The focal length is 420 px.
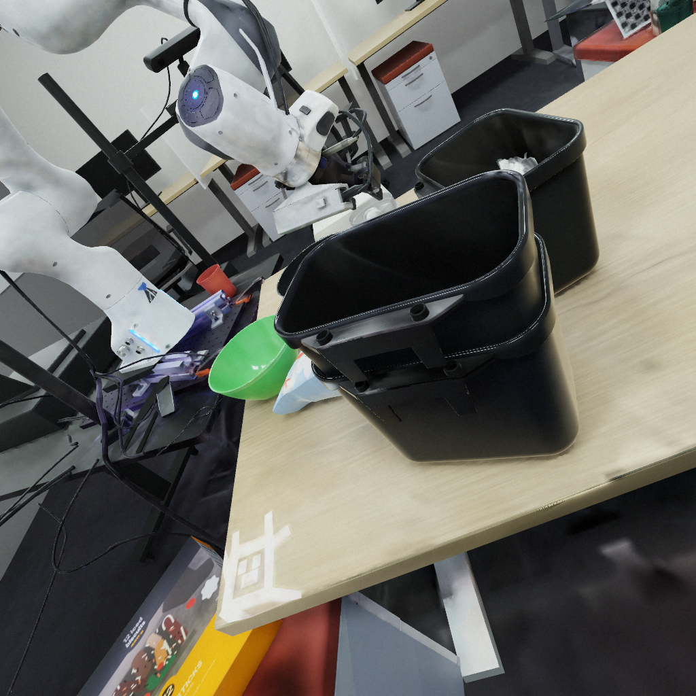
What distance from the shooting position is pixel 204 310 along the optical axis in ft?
3.331

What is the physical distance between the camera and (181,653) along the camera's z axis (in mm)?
603

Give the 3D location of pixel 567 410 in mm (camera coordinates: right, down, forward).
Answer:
(167, 48, 320)

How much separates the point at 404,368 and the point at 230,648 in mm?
515

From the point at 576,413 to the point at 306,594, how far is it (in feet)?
0.968

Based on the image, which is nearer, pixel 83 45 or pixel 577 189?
pixel 577 189

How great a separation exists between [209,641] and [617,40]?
5.979 ft

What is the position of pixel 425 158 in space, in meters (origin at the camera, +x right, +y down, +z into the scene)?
(0.097, -0.238, 0.529)

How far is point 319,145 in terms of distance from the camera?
588 mm

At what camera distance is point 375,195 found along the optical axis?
2.394 feet

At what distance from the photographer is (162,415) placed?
0.835 metres

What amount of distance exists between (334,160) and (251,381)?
0.351 metres

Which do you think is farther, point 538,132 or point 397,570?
point 538,132

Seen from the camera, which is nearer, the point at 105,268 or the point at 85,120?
the point at 105,268

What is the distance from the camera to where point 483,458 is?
375mm

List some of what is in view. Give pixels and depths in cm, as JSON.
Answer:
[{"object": "thick cable", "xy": [136, 491], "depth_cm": 84.7}]

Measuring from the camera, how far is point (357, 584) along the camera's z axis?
395 millimetres

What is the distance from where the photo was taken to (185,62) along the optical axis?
1024 millimetres
